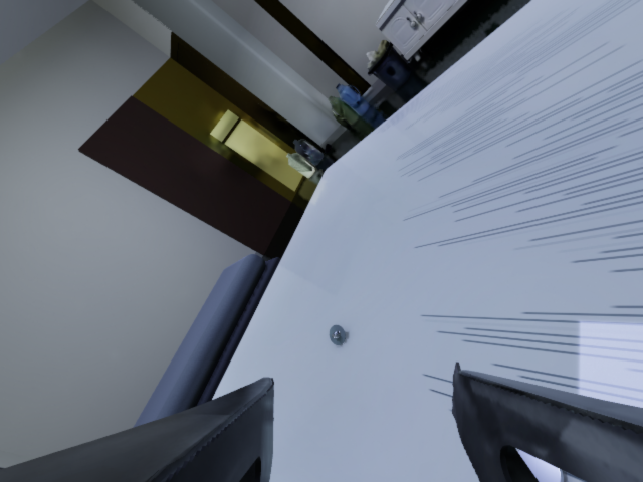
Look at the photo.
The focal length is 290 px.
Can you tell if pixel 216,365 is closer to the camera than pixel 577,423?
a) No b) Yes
a
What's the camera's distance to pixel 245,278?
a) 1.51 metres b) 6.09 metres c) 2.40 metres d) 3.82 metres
a
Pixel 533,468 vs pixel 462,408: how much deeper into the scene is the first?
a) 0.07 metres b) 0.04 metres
a
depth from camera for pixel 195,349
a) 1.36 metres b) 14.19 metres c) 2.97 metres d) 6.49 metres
a
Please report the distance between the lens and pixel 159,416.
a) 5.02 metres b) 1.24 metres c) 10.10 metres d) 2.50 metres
b
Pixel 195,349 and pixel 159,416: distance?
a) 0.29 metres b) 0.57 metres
a
